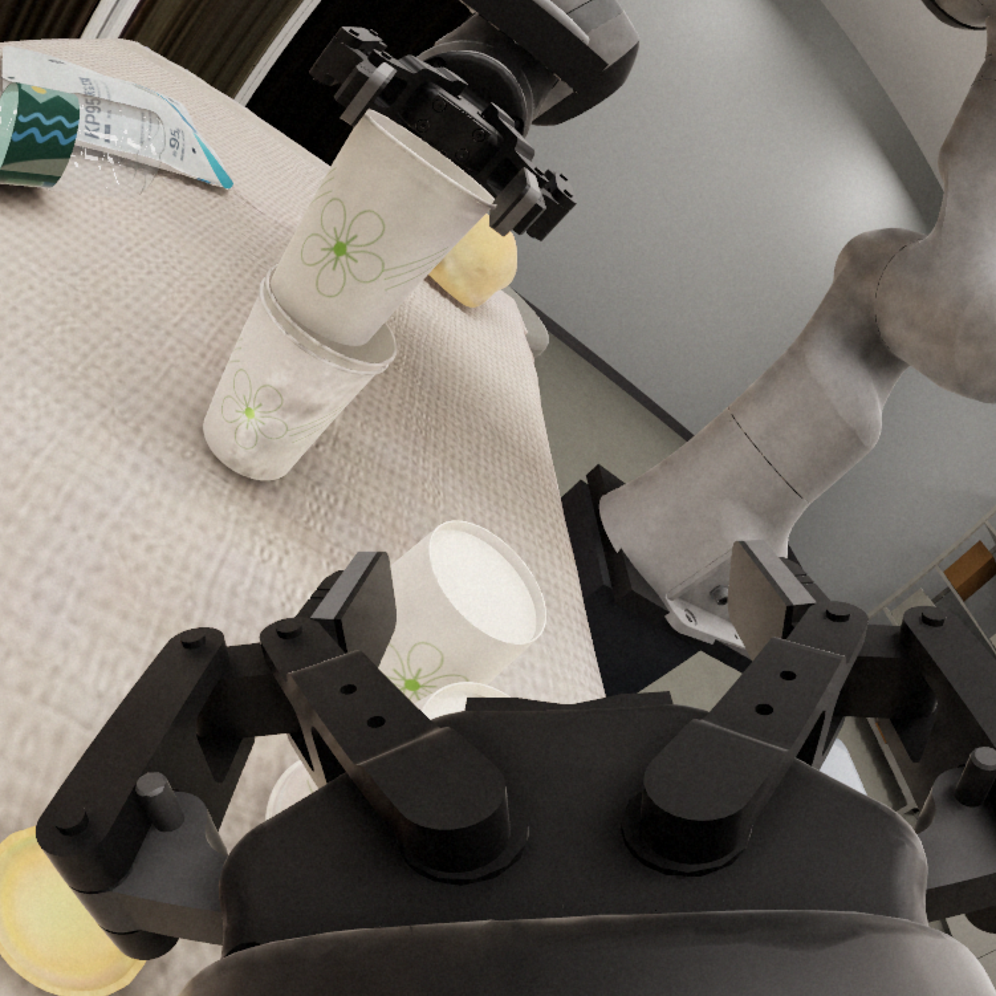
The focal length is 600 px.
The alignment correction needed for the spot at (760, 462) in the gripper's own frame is 6 inches right and 2 inches down.
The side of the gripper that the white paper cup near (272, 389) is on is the left.
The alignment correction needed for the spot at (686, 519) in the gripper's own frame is 4 inches right and 4 inches down.
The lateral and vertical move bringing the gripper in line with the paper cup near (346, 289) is 3 inches left and 3 inches up.
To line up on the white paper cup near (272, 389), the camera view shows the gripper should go up.
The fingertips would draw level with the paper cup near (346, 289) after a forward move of 3 inches.
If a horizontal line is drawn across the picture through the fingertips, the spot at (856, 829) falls below it.
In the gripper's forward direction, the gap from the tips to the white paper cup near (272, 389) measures 4 inches.
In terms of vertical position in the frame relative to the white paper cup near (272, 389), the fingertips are further down.
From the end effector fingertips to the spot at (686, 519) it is 13 inches.
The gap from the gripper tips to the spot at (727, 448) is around 13 inches.
